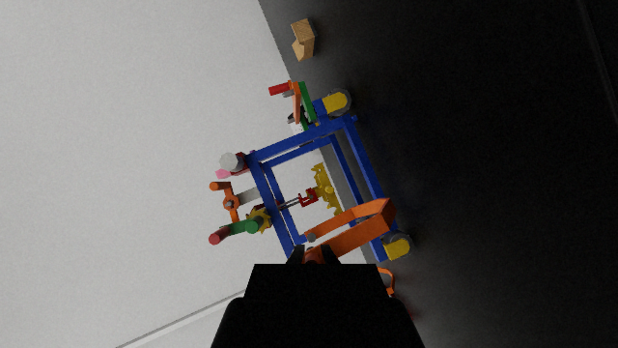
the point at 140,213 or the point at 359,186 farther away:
the point at 140,213
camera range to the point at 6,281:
74.1 centimetres
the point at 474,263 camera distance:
20.0 centimetres
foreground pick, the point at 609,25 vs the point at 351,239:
the point at 609,25
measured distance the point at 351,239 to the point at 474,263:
15.1 centimetres
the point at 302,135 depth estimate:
31.6 centimetres
